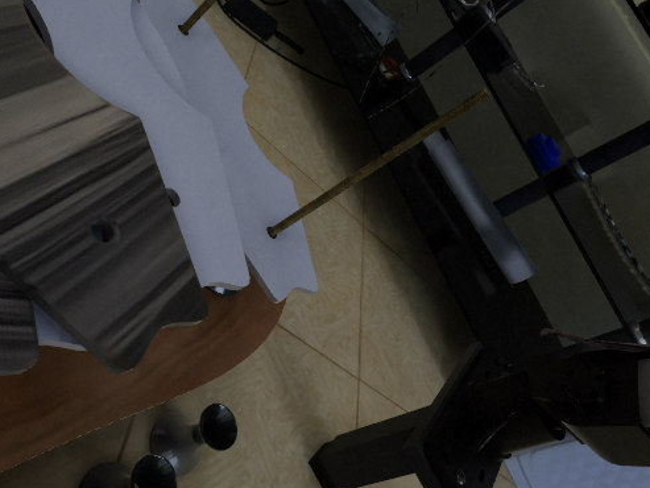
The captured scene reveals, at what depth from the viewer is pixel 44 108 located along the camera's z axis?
233 millimetres

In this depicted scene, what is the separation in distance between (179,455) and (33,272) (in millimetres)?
322

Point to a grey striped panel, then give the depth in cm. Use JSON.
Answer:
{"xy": [37, 189], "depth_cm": 21.4}

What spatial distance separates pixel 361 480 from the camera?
1.885 feet

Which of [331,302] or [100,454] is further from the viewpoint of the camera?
[331,302]

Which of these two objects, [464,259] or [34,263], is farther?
[464,259]

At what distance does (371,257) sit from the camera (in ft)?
2.988

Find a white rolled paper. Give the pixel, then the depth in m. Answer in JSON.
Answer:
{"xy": [483, 218], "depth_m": 1.041}

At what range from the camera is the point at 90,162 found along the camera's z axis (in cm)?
24.0

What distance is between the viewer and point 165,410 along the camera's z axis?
500mm

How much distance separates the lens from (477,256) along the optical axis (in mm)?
1009

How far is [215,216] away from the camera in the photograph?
29.5cm

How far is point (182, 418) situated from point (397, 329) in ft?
1.457

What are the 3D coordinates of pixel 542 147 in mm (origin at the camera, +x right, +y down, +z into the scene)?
(315, -141, 838)

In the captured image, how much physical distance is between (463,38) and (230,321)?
580 millimetres

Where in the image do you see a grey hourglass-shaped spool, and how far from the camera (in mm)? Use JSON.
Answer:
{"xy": [169, 434], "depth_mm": 475}

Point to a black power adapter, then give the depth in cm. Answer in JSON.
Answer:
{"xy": [256, 15], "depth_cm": 93.7}

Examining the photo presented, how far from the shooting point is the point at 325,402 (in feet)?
2.193

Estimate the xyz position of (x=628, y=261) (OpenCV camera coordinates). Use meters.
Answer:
(0.518, 0.030, 0.996)

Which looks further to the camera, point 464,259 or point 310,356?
point 464,259

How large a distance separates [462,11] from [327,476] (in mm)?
716
